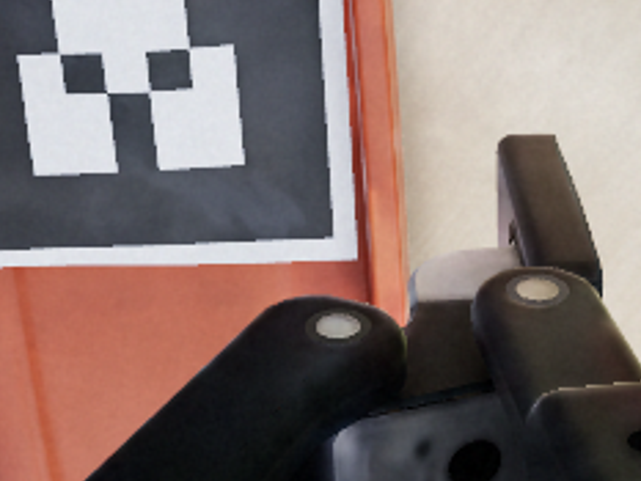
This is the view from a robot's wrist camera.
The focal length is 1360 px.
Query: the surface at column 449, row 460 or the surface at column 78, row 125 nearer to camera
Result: The surface at column 449, row 460
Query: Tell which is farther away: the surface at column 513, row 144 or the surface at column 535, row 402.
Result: The surface at column 513, row 144
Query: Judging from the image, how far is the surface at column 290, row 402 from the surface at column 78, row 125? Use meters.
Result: 0.199 meters
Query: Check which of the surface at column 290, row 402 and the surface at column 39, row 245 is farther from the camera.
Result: The surface at column 39, row 245
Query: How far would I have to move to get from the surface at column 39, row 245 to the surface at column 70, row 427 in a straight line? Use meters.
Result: 0.048 meters
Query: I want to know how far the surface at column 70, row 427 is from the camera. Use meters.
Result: 0.335 meters
